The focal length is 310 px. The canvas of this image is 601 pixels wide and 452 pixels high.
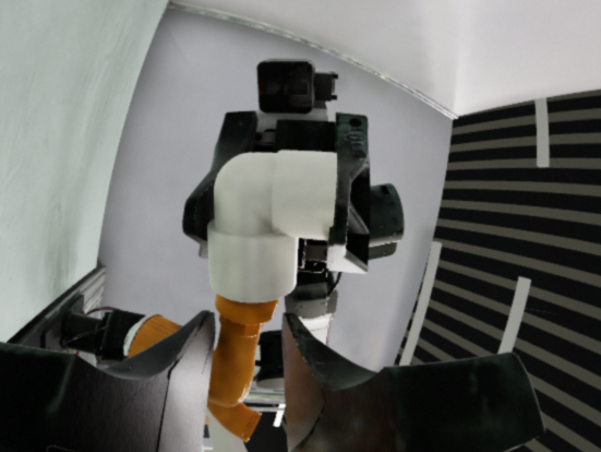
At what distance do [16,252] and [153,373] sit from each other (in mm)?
321

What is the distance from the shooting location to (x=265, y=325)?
0.844 metres

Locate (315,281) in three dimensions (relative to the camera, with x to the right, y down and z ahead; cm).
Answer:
(1.5, 5.2, 29.0)

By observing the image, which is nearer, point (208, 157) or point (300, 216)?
point (300, 216)

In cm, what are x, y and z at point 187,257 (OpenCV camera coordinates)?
(-28.9, 7.7, 75.2)

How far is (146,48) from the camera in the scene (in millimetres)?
584

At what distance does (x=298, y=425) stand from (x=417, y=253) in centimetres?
101.7

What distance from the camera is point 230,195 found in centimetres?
10.4

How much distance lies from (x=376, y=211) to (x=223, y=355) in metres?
0.184

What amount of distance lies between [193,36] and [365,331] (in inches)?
40.65

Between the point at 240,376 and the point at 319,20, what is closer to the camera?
the point at 240,376

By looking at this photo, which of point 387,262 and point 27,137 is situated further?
point 387,262

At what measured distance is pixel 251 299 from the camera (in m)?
0.110

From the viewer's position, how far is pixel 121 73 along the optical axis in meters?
0.471

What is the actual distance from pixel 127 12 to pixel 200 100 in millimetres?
358

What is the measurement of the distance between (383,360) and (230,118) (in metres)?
1.046

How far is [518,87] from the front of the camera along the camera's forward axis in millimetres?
694

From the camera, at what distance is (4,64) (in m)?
0.143

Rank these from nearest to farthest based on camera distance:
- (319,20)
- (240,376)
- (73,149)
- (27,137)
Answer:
(240,376)
(27,137)
(73,149)
(319,20)

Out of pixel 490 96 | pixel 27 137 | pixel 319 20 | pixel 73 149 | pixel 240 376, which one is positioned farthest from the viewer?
pixel 490 96

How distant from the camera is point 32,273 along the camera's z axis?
27.4 cm

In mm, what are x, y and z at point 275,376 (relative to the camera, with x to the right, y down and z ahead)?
(-36, 242, 460)

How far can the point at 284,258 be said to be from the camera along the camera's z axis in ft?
0.366
